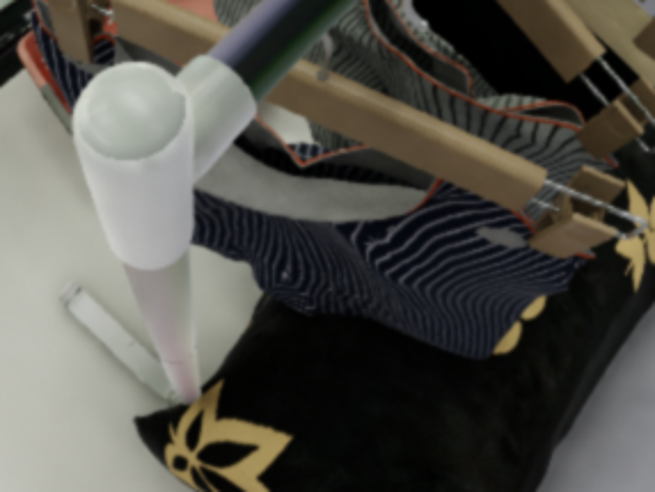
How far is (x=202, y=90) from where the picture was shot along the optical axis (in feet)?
0.490

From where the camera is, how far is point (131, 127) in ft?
0.390

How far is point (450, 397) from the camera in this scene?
483 mm

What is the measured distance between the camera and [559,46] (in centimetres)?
28.6

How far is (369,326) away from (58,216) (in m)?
0.389

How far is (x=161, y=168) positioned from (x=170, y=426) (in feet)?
1.442

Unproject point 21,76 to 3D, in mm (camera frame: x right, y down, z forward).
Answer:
(-376, -194, 722)

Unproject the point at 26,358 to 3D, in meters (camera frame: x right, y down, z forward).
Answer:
(-0.323, 0.116, 0.647)

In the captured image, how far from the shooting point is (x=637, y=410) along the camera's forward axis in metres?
0.492

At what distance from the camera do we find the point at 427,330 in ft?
1.480

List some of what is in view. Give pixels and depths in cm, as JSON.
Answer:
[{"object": "wooden hanger", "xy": [431, 152], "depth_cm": 24.8}, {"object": "clothes rack", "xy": [168, 127], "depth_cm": 12.2}]

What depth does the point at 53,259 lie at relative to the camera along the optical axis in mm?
677

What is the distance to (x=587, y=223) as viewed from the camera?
236mm
